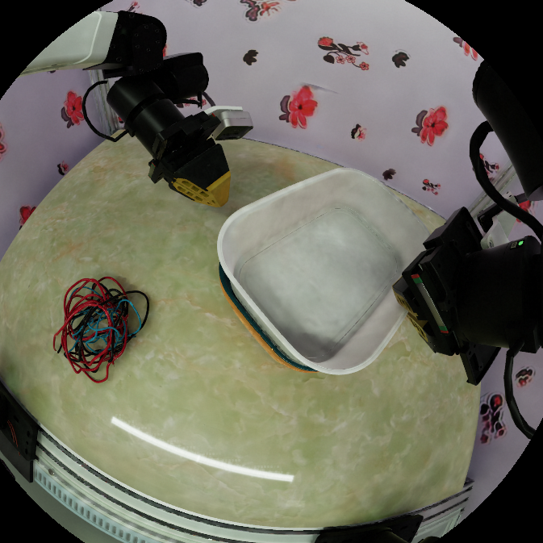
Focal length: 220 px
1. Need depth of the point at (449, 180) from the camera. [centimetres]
I'd say 43.6 centimeters.
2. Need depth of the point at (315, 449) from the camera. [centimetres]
I'd say 19.9 centimeters.
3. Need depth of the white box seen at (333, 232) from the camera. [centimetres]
I'd say 27.6 centimeters.
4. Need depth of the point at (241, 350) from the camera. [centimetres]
I'd say 24.7 centimeters.
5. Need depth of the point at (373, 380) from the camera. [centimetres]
I'd say 25.4 centimeters.
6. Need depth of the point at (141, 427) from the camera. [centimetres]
I'd say 17.5 centimeters.
